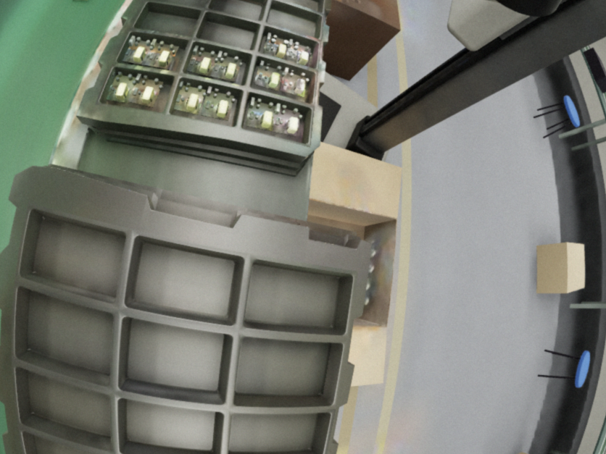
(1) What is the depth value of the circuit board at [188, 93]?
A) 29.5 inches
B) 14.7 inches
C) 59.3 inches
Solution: B
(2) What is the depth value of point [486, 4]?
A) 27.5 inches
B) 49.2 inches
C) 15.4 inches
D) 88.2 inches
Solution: C
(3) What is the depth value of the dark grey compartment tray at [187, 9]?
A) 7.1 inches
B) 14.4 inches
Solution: B
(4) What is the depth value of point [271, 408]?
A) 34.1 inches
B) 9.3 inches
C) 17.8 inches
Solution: B
